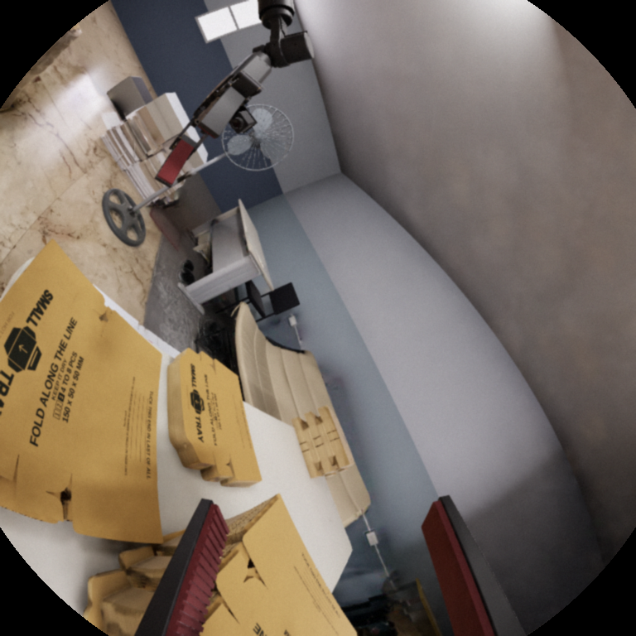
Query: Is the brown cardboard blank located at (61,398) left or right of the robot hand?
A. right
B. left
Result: B
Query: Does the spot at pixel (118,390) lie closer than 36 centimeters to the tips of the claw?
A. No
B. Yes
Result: B
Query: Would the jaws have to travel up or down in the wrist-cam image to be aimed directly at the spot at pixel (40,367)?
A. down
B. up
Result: B
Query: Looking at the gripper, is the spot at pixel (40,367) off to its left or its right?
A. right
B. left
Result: B
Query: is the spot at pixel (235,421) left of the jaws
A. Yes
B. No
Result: A
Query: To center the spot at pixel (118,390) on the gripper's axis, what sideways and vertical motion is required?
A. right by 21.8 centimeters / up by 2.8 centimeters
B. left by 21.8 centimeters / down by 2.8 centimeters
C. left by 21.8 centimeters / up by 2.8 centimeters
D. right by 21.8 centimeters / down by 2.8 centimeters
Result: B
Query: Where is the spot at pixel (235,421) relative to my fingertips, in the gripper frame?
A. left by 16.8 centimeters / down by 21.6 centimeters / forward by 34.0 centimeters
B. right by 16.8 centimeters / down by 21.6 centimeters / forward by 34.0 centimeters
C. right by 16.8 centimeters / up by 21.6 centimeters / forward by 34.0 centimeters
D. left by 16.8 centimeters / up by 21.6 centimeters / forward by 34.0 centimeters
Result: A
